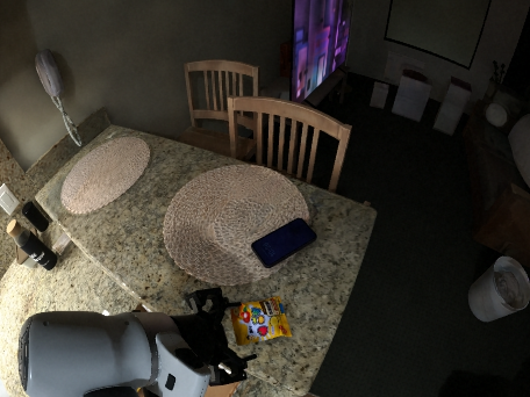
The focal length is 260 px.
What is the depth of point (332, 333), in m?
0.474
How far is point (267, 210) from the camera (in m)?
0.649
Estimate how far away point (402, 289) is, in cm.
152.4
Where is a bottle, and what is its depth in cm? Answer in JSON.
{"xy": [38, 250], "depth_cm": 57.5}
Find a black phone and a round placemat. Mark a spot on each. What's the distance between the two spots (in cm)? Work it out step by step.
Black phone: pixel (289, 235), depth ≈ 59.1 cm
Round placemat: pixel (262, 195), depth ≈ 67.8 cm
Offset across the image ≈ 12.3 cm
Depth offset = 67.8 − 59.1 = 8.7 cm
Total distance = √(offset across the image² + depth offset²) = √(12.3² + 8.7²) = 15.1 cm
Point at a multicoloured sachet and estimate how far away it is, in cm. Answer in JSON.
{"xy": [249, 318], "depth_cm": 47.2}
